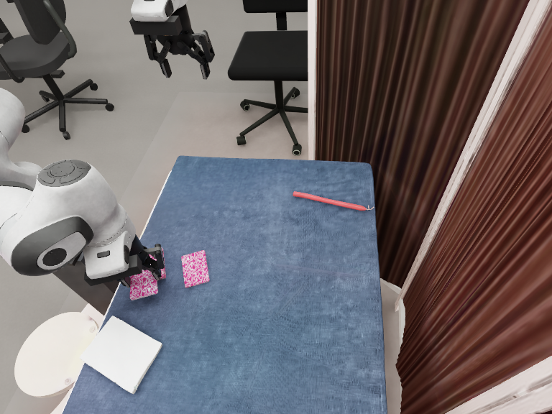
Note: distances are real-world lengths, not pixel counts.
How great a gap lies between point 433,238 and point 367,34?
59.6 centimetres

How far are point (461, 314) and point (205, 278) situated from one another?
555mm

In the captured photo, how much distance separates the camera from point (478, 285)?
64.1cm

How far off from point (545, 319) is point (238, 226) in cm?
64.9

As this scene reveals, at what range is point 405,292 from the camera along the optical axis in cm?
132.1

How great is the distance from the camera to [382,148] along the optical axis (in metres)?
0.973

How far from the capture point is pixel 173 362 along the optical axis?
70.6cm

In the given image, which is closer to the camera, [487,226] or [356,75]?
[487,226]

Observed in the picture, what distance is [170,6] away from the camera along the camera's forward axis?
0.645 m

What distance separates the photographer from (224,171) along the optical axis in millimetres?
1040

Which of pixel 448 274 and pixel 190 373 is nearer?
pixel 190 373

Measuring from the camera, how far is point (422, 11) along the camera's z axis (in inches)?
26.70

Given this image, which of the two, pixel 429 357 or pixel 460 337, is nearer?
pixel 460 337

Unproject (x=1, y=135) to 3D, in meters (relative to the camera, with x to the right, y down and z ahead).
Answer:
(-0.525, -0.137, 0.665)

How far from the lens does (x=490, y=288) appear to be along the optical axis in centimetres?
59.6

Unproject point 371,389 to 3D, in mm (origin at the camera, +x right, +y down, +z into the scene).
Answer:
(177, 339, 649)

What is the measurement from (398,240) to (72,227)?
3.268ft

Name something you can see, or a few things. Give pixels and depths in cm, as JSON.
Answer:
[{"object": "office chair", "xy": [270, 49], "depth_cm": 190.3}, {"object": "long red candle", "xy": [310, 197], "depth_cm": 93.7}]
